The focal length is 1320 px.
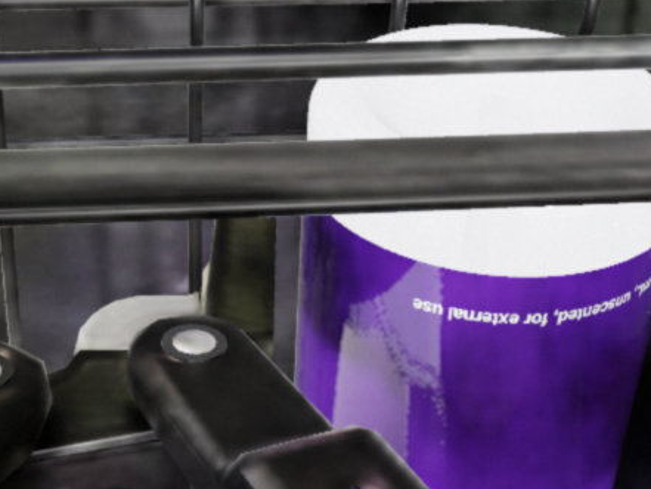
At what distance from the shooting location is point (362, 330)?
16.2 cm

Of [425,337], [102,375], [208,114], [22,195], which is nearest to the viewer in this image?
[22,195]

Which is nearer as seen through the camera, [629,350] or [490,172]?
[490,172]

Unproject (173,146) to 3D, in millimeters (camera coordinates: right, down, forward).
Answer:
(-12, -8, 108)

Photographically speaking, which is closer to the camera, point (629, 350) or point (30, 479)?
point (30, 479)

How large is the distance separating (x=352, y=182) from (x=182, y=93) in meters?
0.12

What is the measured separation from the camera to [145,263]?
23.4cm

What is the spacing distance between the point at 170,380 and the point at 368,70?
0.160ft

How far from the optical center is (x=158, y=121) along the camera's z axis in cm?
21.8

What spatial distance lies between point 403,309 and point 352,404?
1.9 cm

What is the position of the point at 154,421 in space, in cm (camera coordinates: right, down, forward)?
(-1.5, 1.5, 11.2)

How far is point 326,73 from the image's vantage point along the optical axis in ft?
0.47

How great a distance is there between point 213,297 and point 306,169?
29 mm

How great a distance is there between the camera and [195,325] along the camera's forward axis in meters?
0.12

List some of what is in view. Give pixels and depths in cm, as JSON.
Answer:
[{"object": "black dish rack", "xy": [543, 178], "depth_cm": 10.7}]

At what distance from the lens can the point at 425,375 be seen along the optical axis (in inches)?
6.30

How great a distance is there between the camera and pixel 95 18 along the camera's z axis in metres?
0.20

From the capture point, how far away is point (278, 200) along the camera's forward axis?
102mm
